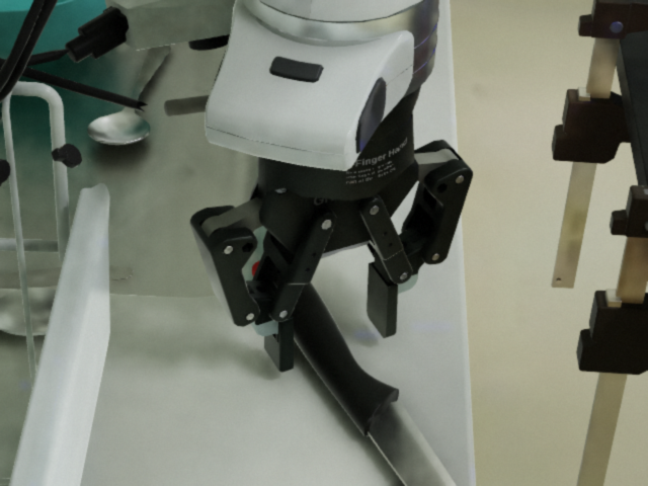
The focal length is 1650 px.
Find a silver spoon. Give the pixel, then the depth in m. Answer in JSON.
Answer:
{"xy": [124, 129], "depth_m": 1.247}

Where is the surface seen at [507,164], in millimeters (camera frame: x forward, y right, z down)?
(2442, 271, -116)

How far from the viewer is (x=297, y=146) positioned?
667 millimetres

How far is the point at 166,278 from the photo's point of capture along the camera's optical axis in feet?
3.66

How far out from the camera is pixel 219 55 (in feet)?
4.38

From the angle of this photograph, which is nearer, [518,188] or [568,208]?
[568,208]

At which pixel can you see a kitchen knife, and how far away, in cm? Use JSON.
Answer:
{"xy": [398, 430], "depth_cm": 81.3}

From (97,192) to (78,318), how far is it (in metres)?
0.08

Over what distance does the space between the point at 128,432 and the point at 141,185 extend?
0.41 meters

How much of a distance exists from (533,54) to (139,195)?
1.58 metres

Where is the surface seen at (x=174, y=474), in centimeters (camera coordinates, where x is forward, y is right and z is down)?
(79.7, -7.2, 11.1)

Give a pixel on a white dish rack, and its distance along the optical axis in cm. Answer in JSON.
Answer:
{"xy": [47, 459], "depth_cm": 62.4}

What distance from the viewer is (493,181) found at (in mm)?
2408

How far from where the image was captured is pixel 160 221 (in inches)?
45.85

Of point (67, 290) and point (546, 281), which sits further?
point (546, 281)

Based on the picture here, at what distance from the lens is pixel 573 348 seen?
2141 millimetres

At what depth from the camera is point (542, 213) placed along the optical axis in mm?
2356

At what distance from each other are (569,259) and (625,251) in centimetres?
27.4

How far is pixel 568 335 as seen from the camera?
2160 millimetres

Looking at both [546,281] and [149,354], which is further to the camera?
[546,281]
